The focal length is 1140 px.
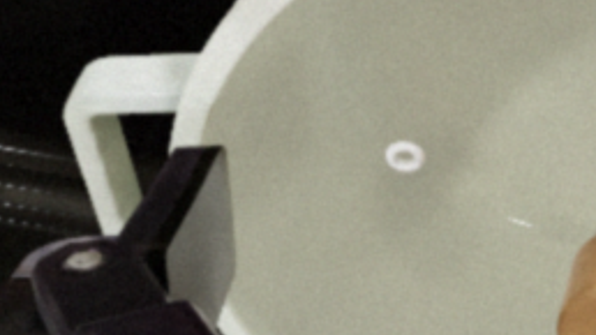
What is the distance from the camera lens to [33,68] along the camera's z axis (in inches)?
17.83

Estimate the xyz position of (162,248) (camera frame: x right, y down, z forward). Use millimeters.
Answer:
(-16, 10, 140)

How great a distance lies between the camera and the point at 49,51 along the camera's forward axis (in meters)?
0.445

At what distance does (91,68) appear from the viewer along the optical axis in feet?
1.014

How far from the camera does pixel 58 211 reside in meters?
0.487

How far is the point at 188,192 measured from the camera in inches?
6.18

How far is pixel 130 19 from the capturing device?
42.5 centimetres

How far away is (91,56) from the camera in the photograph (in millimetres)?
442

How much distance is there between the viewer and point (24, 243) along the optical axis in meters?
0.484

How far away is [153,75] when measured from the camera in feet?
0.983
